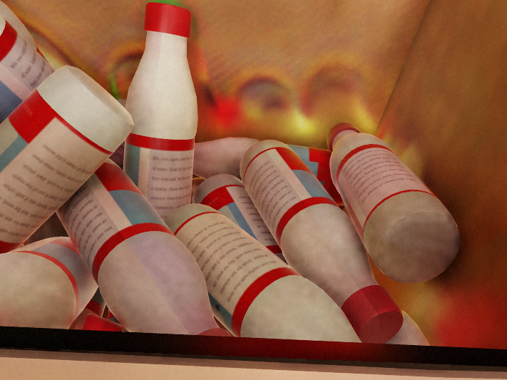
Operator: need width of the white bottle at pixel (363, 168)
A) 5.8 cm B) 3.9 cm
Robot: B
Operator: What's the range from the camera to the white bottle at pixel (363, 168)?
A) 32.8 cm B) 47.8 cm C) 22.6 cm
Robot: C
